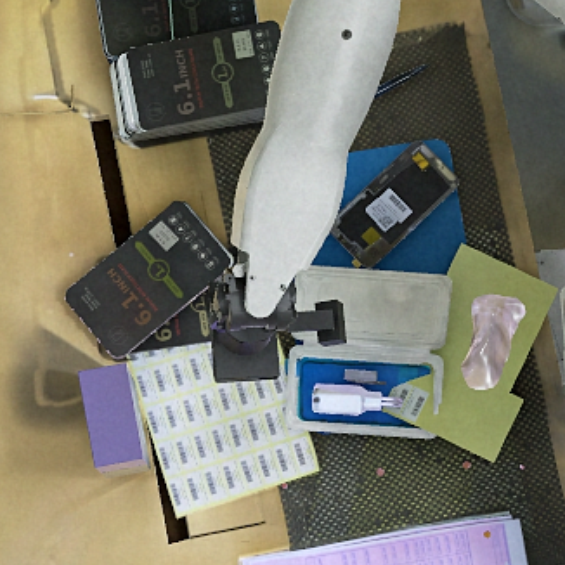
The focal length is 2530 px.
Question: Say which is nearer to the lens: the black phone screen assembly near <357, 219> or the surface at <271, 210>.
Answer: the surface at <271, 210>

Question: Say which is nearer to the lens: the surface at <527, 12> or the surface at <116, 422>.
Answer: the surface at <116, 422>

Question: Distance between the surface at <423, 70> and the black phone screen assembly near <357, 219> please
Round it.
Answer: about 0.2 m

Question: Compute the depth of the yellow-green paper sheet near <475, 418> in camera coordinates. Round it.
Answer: about 2.7 m

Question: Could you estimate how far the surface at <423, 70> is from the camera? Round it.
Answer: about 2.8 m

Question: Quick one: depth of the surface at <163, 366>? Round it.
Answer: about 2.8 m

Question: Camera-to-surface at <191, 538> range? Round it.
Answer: about 2.8 m

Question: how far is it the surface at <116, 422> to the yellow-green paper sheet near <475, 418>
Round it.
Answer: about 0.4 m

